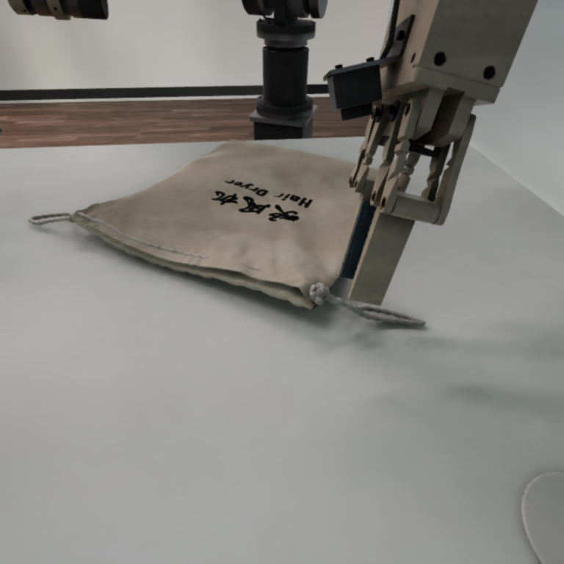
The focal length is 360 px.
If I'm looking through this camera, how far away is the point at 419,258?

341 mm

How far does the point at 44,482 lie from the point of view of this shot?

193 mm

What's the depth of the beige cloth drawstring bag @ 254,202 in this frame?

406 mm

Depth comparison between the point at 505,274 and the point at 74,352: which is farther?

the point at 505,274

